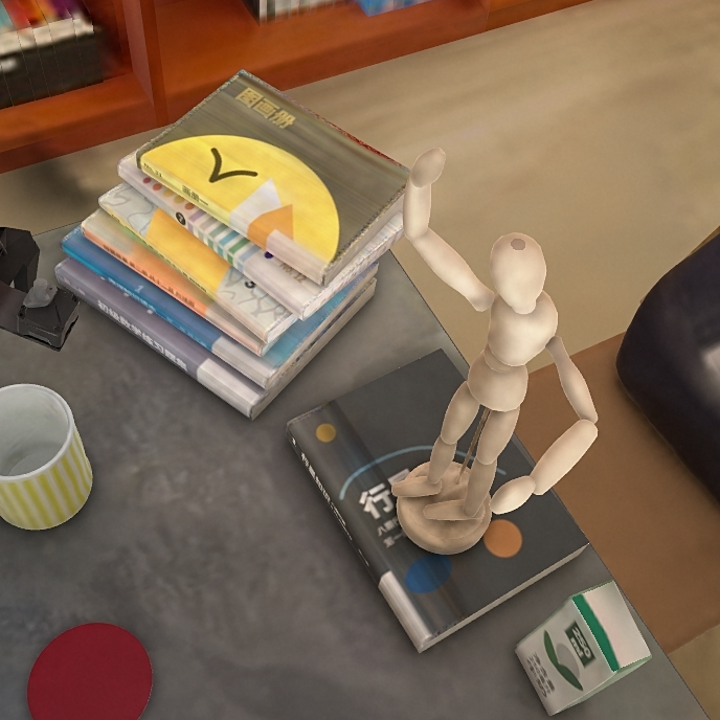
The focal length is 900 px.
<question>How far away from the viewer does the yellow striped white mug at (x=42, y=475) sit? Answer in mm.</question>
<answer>639 millimeters</answer>
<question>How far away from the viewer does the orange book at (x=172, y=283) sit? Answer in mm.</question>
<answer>782 millimeters</answer>
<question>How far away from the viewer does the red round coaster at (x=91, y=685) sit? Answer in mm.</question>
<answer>649 millimeters</answer>
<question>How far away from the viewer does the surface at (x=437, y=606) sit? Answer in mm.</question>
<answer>681 millimeters</answer>
